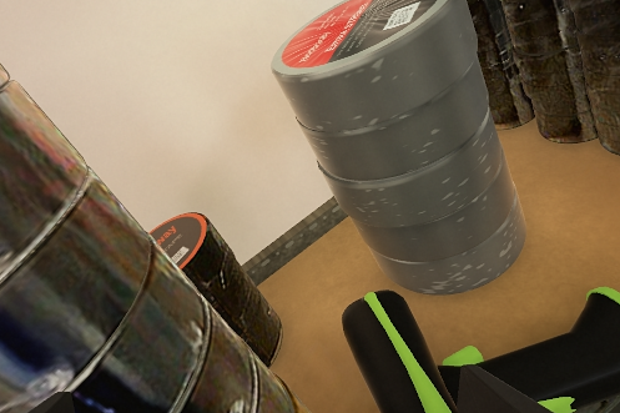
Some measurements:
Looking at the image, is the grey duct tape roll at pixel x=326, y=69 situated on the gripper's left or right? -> right
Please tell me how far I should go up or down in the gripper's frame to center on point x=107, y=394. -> down by 5.9 centimeters
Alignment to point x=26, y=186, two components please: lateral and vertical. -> left by 8.8 centimeters and up by 2.6 centimeters
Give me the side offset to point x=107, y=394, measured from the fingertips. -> left by 6.3 centimeters
